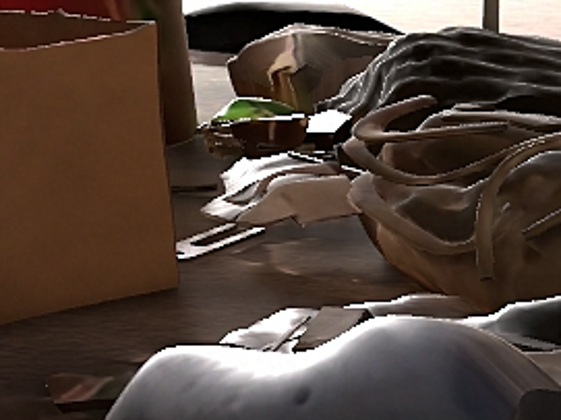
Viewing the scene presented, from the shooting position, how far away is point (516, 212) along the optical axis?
915 mm

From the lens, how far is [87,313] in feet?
3.051

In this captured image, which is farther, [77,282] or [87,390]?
[77,282]

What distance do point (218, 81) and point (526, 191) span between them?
785mm

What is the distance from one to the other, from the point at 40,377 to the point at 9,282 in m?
0.086

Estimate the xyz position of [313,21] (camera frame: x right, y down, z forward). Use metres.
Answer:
(0.033, -0.187, 1.814)

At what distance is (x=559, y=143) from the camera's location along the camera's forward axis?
92.3cm

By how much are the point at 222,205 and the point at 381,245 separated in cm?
18.4

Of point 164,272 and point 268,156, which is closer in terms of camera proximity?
point 164,272

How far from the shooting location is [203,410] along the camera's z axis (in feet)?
2.094

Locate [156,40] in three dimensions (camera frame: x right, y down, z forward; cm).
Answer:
(-6.4, -8.8, 94.5)

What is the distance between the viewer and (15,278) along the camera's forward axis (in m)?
0.903

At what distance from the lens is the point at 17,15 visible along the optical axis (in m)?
1.033

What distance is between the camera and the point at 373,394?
1.965ft

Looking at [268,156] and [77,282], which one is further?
[268,156]

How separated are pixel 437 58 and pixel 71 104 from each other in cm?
37.0

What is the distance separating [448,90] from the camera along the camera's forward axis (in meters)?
1.177
